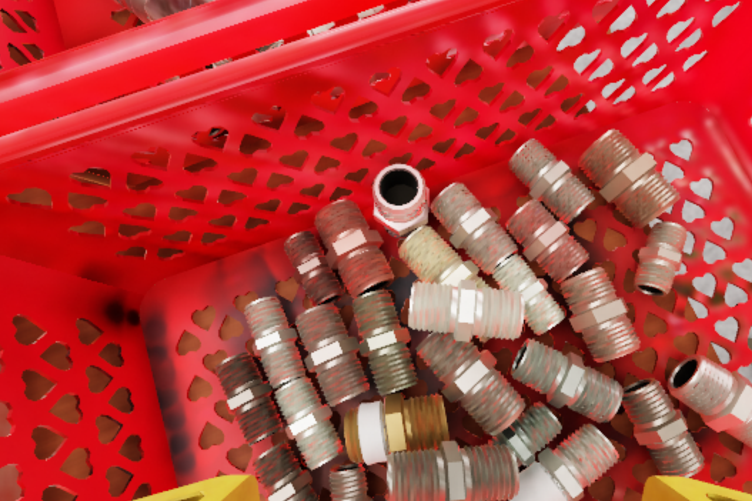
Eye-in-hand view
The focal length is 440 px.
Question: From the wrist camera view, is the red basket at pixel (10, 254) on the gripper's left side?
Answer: Yes

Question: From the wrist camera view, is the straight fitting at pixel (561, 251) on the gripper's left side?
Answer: No

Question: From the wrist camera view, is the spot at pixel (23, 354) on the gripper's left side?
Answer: Yes

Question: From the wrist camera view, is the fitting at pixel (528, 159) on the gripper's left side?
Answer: No

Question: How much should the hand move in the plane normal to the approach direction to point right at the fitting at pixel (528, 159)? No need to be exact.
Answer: Right 4cm, up 5cm

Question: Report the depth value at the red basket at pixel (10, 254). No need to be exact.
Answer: 15cm

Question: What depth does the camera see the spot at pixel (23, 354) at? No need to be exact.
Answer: 15cm

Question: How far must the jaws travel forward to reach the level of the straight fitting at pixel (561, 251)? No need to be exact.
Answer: 12cm

